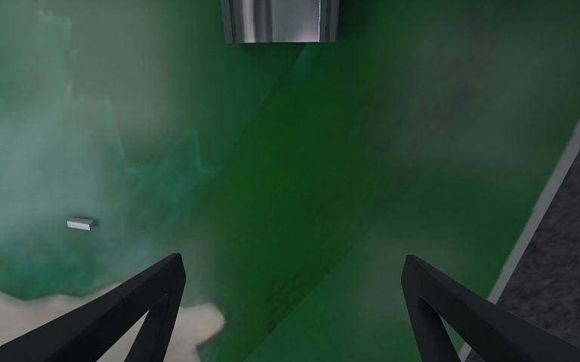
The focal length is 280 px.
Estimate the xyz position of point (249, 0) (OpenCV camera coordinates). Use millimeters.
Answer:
(-24, -105, 165)

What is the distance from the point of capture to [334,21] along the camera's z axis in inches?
6.17

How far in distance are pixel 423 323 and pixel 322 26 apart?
0.151m

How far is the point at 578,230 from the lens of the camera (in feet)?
3.958

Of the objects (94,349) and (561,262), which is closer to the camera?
(94,349)

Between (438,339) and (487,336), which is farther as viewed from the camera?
(438,339)

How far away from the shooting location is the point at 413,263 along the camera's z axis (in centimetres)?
9.9

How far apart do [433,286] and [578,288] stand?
6.309 ft

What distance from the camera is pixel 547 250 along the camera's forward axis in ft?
4.122

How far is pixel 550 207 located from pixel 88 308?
5.107 ft

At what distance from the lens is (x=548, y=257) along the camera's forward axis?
1277mm

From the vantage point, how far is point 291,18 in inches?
6.65

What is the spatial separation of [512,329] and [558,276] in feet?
5.927

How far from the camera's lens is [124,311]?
0.073 m

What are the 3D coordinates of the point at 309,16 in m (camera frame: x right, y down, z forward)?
(0.011, -0.098, 0.168)

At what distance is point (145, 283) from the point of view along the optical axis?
3.24 inches

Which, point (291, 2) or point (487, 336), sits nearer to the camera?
point (487, 336)
